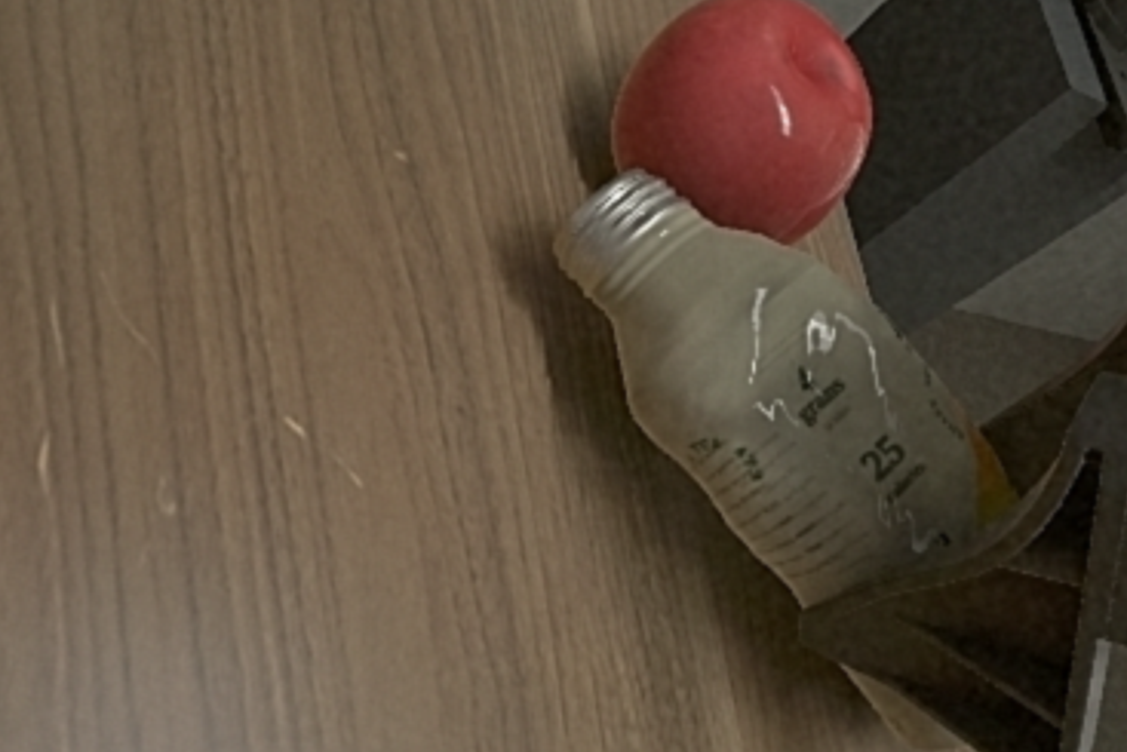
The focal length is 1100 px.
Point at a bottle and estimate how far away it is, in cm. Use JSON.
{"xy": [815, 452], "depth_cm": 27.2}
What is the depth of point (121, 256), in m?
0.248
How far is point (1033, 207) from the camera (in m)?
0.718
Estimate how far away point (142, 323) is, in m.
0.246
